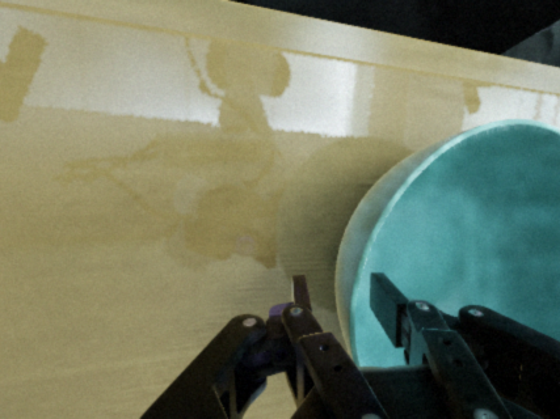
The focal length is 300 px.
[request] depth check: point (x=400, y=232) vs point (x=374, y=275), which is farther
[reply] Point (x=400, y=232)
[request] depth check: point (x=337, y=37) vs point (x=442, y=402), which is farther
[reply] Point (x=337, y=37)
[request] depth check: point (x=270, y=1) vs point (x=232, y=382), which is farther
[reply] Point (x=270, y=1)
